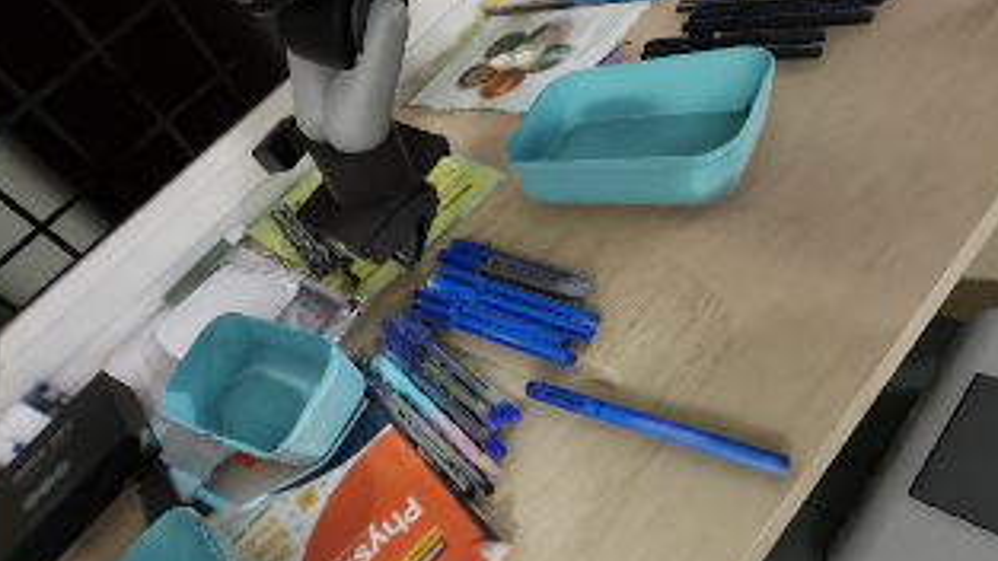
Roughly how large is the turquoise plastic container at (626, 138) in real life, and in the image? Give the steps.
Actual size ≈ 18.0 cm
Edge pixels: (520, 124), (764, 124)
Size in pixels = 764 − 520 = 244 px
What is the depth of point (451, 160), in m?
0.565
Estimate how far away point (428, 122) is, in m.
0.642
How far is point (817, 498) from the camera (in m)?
0.885
